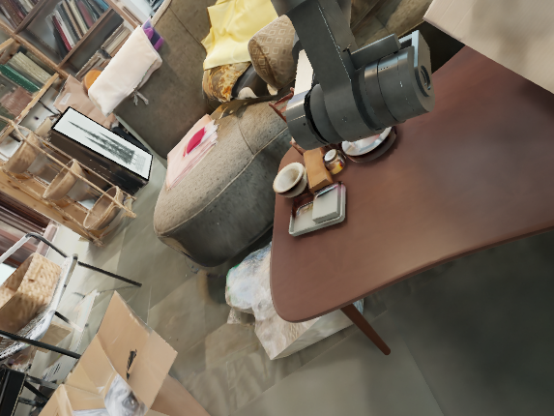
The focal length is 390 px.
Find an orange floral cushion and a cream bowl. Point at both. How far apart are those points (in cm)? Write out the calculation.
Orange floral cushion: pixel (228, 88), depth ≈ 159.1 cm
Cream bowl: pixel (286, 179), depth ≈ 121.6 cm
Offset in the image plane ≈ 44.8 cm
Depth offset = 159.1 - 121.6 = 37.5 cm
Straight-line distance = √(offset in the image plane² + depth offset²) = √(44.8² + 37.5²) = 58.4 cm
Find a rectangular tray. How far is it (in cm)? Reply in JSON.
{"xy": [315, 205], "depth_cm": 105.4}
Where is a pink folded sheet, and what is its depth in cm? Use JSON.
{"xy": [175, 165], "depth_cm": 179.2}
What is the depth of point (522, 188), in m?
0.725
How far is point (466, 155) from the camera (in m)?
0.853
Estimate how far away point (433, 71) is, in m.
1.379
